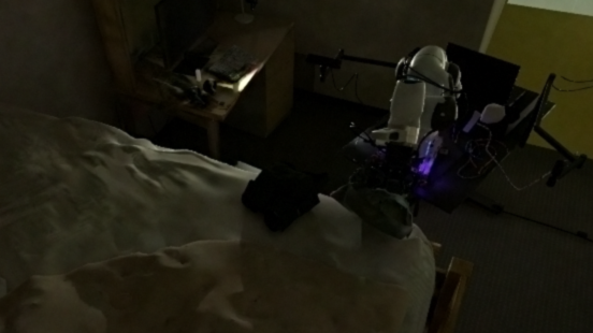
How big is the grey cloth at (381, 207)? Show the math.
True size ≈ 21.2 cm
Opposite edges: (342, 186), (412, 225)
Size in the image = √((412 - 342)² + (225 - 186)²) = 80 px
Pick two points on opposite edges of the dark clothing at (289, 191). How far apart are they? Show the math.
True size ≈ 19.1 cm
Opposite edges: (265, 166), (307, 211)
Size in the image = √((307 - 265)² + (211 - 166)²) = 62 px
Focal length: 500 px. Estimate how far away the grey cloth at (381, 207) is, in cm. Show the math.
Depth = focal length · true size / size in the image = 500 · 21.2 / 80 = 132.5 cm
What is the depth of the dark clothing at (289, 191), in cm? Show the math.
Depth = focal length · true size / size in the image = 500 · 19.1 / 62 = 154.0 cm
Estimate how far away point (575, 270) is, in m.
2.77
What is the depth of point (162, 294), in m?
1.28
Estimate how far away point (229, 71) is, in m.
2.98
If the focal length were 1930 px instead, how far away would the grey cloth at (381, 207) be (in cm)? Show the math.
Depth = focal length · true size / size in the image = 1930 · 21.2 / 80 = 511.4 cm
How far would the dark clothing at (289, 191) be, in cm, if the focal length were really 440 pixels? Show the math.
Depth = focal length · true size / size in the image = 440 · 19.1 / 62 = 135.5 cm
